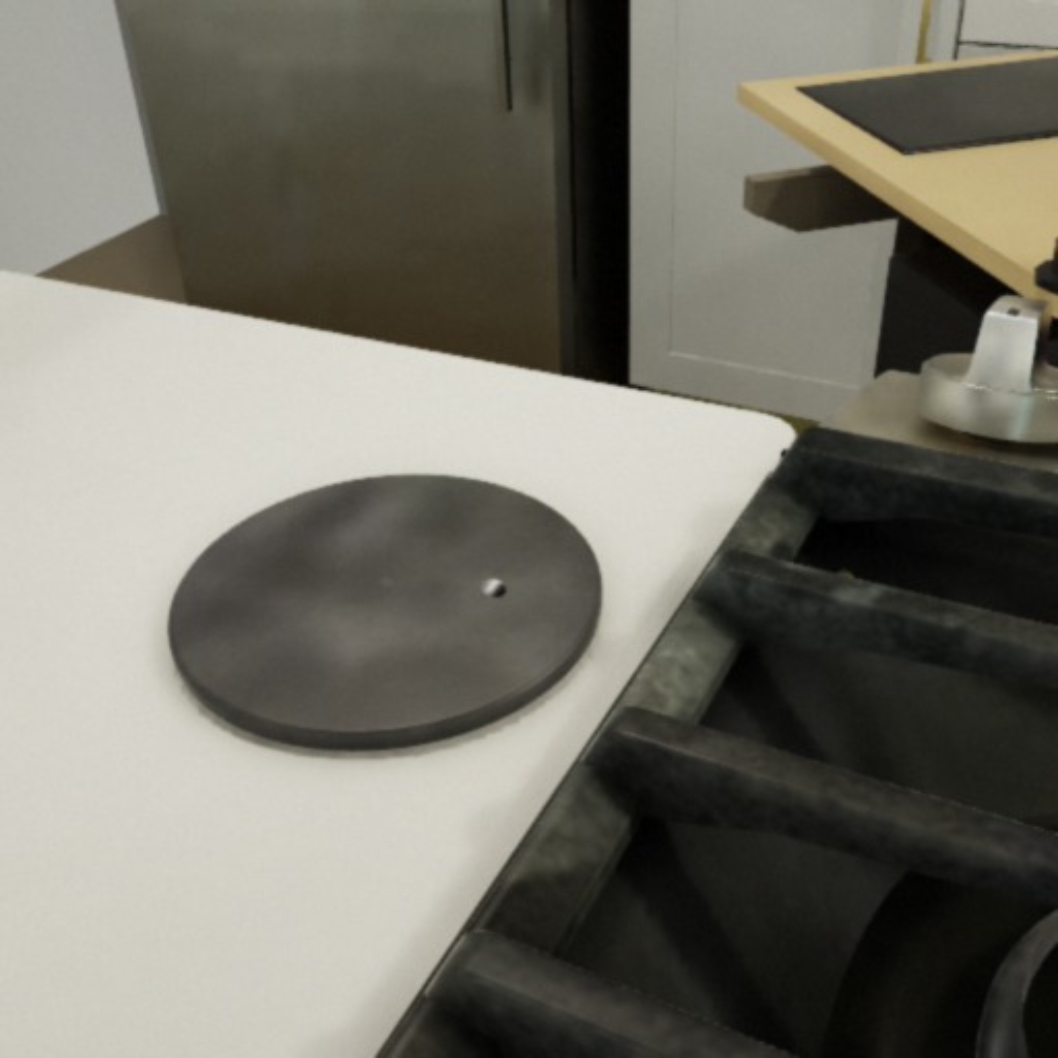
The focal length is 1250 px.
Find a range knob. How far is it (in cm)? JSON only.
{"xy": [1007, 346], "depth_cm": 36.5}
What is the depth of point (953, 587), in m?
0.328
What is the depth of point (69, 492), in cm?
37.6
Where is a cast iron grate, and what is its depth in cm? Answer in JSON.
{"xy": [538, 1017], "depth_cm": 19.1}
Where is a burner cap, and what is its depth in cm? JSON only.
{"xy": [317, 631], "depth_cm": 30.4}
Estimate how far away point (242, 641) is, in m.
0.303
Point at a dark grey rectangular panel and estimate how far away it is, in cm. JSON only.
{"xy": [997, 106], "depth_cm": 126.0}
